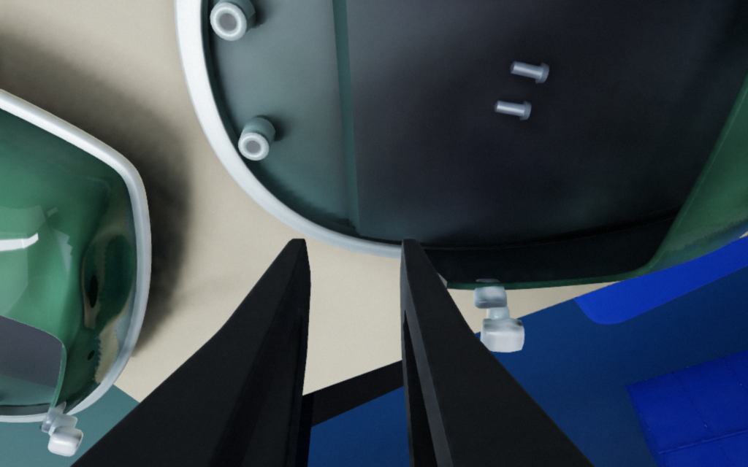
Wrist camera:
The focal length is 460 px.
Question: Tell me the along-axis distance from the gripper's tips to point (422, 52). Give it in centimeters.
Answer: Close to 5.9 centimeters.

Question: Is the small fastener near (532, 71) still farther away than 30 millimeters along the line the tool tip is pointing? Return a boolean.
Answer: true

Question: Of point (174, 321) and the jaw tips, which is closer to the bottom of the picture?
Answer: Point (174, 321) is nearer the bottom of the picture than the jaw tips.

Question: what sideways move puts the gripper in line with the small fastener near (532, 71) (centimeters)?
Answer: 4.9 centimeters to the right, more or less.

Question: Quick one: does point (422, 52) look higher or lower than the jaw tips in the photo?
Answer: In the photo, point (422, 52) appears higher than the jaw tips.

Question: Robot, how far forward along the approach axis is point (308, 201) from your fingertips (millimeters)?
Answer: Close to 55 millimeters.

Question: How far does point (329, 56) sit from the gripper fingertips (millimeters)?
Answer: It measures 66 millimeters.

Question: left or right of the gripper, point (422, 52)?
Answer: I'm going with right.

